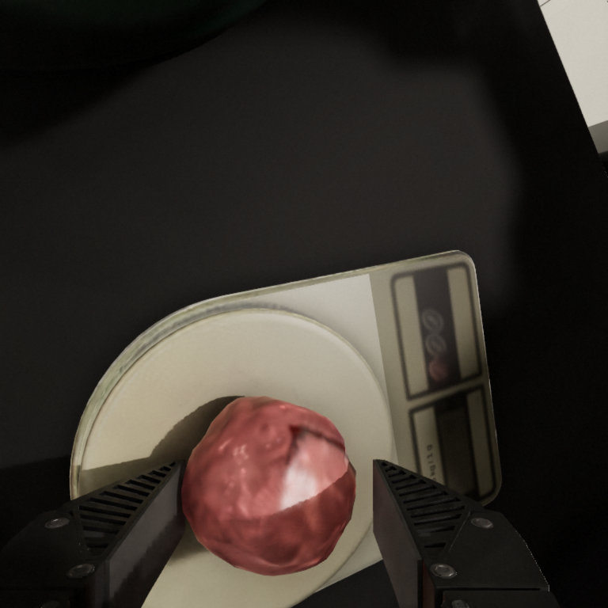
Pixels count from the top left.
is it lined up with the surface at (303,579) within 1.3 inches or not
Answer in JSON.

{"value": false}

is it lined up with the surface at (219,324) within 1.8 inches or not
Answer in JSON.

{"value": false}

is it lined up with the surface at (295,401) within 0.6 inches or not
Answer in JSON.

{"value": false}

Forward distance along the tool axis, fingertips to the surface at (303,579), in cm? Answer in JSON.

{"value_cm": 3.0}

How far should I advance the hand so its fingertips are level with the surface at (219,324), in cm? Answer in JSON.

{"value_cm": 0.9}

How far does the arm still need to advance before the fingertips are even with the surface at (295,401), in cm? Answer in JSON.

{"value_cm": 2.4}

